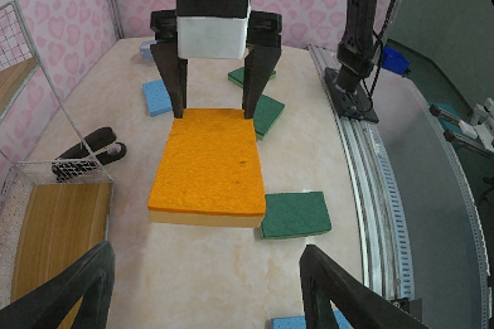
How far into the scene is the green cleaning sponge @ (x=306, y=214), counting from the camera, in centimeters?

32.1cm.

Quick one: is the orange cleaning sponge @ (x=201, y=178) under 10cm wide?

Yes.

Give me the direct distance from the orange cleaning sponge @ (x=201, y=178) to the green cleaning sponge @ (x=306, y=214). [centimeters]

24.7cm.

